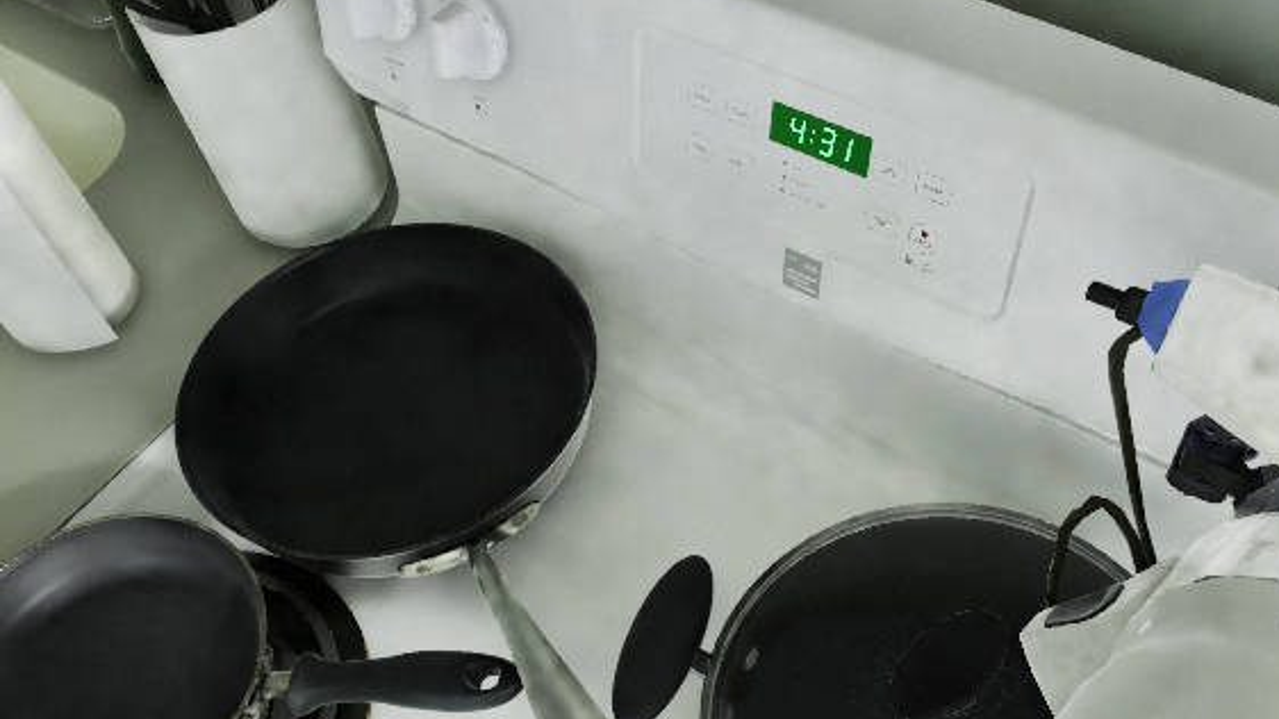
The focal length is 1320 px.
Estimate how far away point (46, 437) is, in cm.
91.4
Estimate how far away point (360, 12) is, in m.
0.780
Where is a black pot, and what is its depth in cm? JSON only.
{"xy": [638, 699], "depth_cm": 64.0}
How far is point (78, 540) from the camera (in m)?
0.816
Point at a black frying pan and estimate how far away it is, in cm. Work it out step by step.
Location: (381, 362)
Edge pixels: (391, 575), (589, 309)
Apparent size = √((589 - 391)² + (575 - 309)²) = 332 px
Real size ≈ 21.1 cm
Distance from the camera = focal length · real size / apparent size = 1320 · 21.1 / 332 = 83.9 cm
